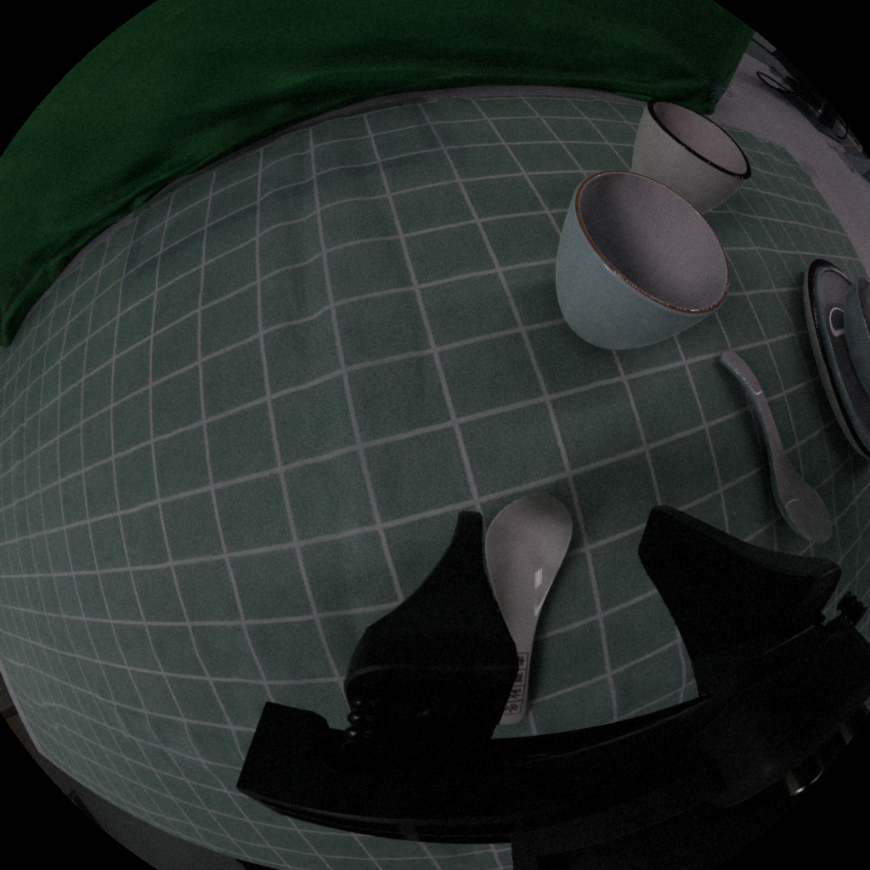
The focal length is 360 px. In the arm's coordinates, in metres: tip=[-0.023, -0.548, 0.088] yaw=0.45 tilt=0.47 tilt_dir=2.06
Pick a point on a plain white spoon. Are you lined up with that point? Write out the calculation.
Plain white spoon: pixel (805, 521)
Going straight down, the gripper lands at: (543, 521)
Gap right in the picture ≈ 0.193 m
Gap up in the picture ≈ -0.014 m
Picture right, in the arm's axes = (cos(yaw), sin(yaw)) = (cos(0.45), sin(0.45)) = (0.900, 0.435)
Picture up, in the arm's axes = (-sin(yaw), cos(yaw)) = (-0.435, 0.900)
Move = gap right × picture right + gap up × picture up = 0.193 × (0.900, 0.435) + (-0.014) × (-0.435, 0.900) = (0.180, 0.071) m
Target = tip + move = (-0.023, -0.548) + (0.180, 0.071) = (0.157, -0.477) m
Distance to move = √(0.180² + 0.071²) = 0.193 m
Lined up (within 0.02 m)? 0.193 ≥ 0.02, so no
